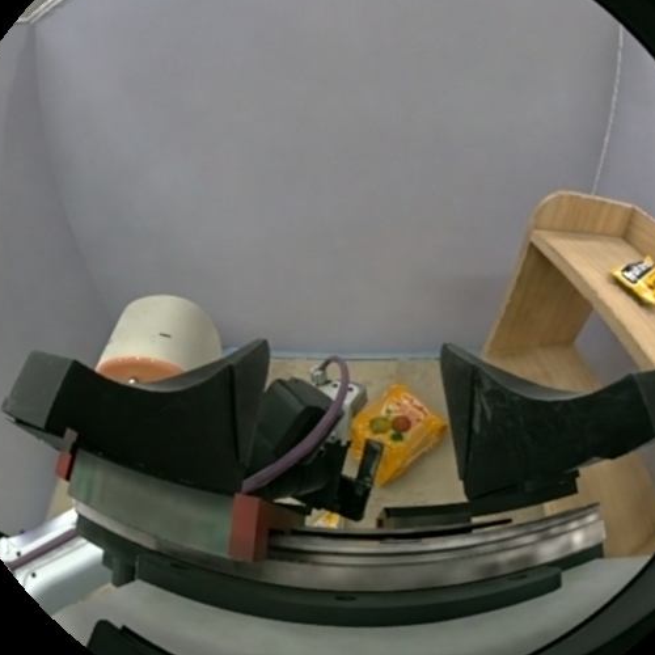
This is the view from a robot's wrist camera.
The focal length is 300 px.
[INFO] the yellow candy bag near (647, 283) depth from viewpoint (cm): 17.3
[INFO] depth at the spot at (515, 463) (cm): 7.2
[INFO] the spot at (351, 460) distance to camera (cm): 53.8
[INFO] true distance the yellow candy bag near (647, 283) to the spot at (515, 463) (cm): 28.2
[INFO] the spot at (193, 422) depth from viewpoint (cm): 8.4
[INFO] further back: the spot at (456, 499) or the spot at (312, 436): spot at (456, 499)
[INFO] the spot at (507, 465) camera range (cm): 7.7
